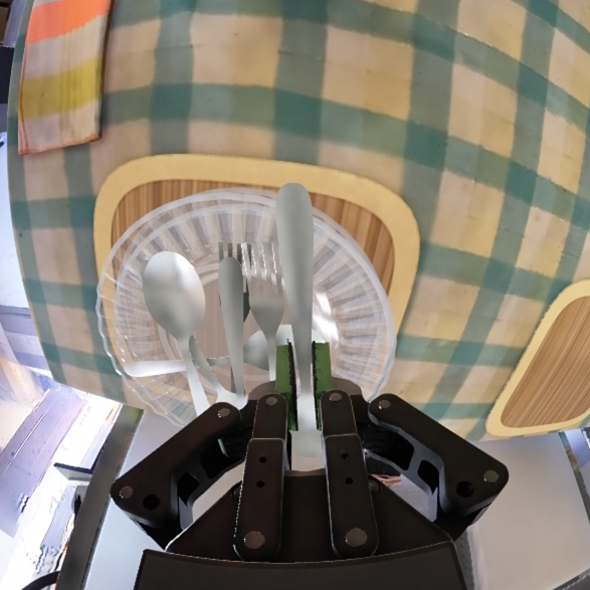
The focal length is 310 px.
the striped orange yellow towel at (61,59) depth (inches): 6
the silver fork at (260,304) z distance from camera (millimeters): 192
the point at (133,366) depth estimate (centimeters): 23
